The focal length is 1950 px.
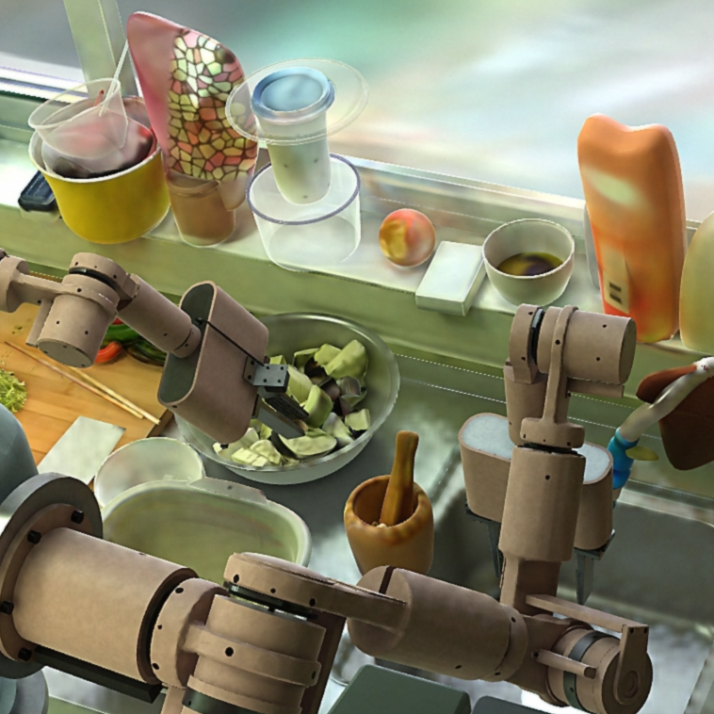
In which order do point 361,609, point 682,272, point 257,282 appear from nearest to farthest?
point 361,609
point 682,272
point 257,282

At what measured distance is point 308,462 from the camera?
2197mm

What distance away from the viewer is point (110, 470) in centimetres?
225.4

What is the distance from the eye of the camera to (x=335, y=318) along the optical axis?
7.764ft

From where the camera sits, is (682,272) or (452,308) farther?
(452,308)

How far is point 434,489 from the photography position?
7.334ft

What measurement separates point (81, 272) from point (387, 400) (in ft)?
1.505

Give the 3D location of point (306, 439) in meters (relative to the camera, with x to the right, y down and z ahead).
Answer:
(-0.058, 0.095, 2.257)

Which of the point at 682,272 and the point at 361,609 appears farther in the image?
the point at 682,272

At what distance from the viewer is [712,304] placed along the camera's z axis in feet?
6.869

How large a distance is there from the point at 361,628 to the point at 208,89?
89.9cm

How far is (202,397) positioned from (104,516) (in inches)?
7.89

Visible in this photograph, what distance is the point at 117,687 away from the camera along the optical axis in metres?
1.532

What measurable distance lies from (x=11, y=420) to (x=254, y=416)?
0.567 meters

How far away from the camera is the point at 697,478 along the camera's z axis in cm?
219.9

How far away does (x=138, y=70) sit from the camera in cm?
229.6

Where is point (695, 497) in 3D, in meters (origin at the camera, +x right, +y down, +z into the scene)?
(0.377, 0.157, 2.177)
